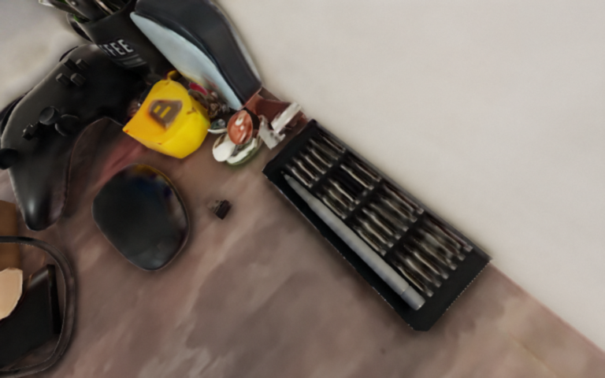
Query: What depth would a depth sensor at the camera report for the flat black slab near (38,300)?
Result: That's 0.250 metres.
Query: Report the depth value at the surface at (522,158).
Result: 0.099 metres or so.
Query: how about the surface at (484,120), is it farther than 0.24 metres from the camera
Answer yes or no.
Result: No
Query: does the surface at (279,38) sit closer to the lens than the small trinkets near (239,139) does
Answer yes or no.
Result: Yes
